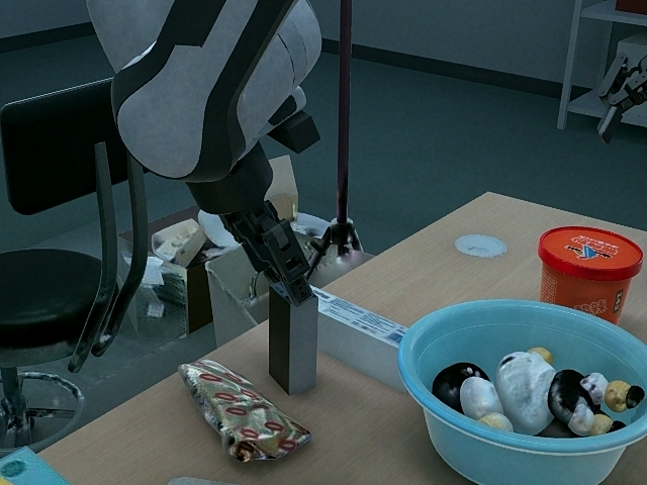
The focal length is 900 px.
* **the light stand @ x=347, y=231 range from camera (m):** 2.146
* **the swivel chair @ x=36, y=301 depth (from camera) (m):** 1.398
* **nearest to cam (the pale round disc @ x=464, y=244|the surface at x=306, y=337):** surface at x=306, y=337
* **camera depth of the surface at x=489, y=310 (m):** 0.914
